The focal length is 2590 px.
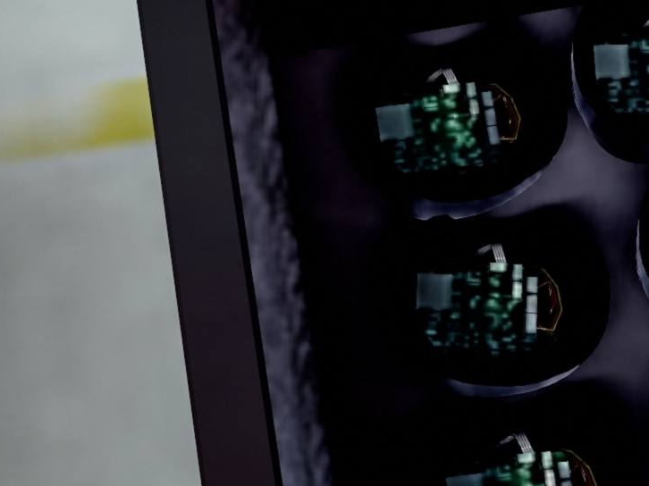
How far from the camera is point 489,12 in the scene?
3.722 feet

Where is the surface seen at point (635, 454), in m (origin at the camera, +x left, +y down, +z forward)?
(-0.122, 0.083, 1.018)

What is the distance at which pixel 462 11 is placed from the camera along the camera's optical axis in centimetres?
112.9

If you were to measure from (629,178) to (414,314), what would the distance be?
0.362 feet

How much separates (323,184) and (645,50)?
149mm

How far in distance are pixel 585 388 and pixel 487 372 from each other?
4.3cm

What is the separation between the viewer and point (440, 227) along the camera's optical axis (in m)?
1.055

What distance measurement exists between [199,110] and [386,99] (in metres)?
0.354

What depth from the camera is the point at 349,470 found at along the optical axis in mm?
1072

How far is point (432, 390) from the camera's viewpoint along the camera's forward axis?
3.546 feet

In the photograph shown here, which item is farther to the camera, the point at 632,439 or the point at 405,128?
the point at 405,128

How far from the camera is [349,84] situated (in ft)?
3.708

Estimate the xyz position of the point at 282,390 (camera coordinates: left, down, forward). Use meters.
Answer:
(0.013, 0.046, 0.800)

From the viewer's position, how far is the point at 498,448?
1.049 m

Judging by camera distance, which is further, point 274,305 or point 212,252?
point 274,305

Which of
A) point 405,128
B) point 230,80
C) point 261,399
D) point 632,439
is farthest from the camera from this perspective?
point 405,128

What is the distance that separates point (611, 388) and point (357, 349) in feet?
0.352

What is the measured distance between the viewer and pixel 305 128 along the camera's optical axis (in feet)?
3.691

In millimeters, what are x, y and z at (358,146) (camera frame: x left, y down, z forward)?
(-14, -40, 1073)

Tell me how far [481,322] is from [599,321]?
4.9cm

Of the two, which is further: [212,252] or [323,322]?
[323,322]

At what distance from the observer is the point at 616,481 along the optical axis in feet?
3.422

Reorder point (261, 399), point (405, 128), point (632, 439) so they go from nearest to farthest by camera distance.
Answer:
point (261, 399), point (632, 439), point (405, 128)
